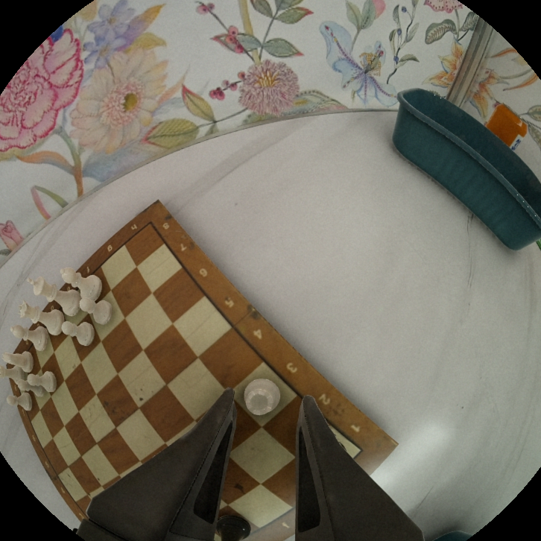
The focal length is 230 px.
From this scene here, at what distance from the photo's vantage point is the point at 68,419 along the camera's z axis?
0.289 ft

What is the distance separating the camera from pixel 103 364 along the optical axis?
108mm

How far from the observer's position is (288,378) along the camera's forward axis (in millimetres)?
108

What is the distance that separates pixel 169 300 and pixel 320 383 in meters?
0.098

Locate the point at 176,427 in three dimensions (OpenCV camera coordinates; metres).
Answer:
(-0.051, 0.085, 0.095)

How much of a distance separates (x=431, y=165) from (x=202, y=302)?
10.04 inches

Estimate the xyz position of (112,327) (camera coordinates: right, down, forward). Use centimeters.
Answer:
(-10.2, 3.6, 11.8)

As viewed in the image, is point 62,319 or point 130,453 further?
point 62,319

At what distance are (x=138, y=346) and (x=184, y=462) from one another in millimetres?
92

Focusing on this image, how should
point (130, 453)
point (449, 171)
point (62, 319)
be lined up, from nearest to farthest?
point (130, 453) → point (62, 319) → point (449, 171)

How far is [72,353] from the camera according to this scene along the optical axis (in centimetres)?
10.9

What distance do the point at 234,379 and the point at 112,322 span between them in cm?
8.8

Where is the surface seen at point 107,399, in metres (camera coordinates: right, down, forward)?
(-0.102, 0.079, 0.098)

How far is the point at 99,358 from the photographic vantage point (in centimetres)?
10.9

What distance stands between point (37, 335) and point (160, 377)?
11.9 cm

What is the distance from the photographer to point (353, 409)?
9.9 cm

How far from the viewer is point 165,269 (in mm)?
135

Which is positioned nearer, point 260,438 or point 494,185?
point 260,438

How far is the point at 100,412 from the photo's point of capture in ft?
0.309

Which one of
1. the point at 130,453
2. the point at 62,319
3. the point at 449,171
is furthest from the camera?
the point at 449,171

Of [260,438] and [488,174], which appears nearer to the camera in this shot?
[260,438]

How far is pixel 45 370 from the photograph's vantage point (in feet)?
0.330
